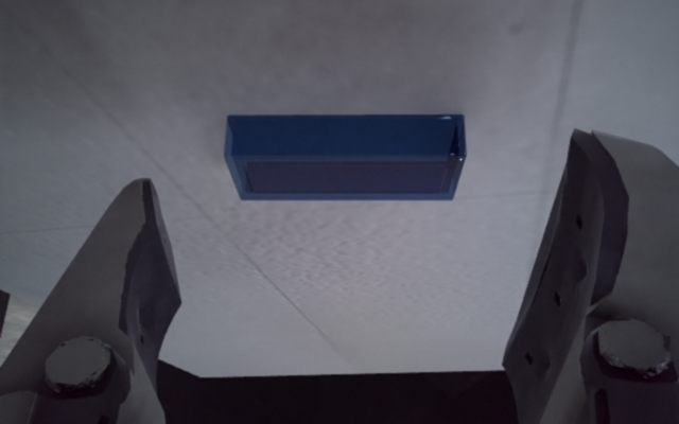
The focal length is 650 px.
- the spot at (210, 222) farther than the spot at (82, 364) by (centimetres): 11
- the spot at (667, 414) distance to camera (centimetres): 7
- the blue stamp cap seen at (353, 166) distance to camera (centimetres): 13
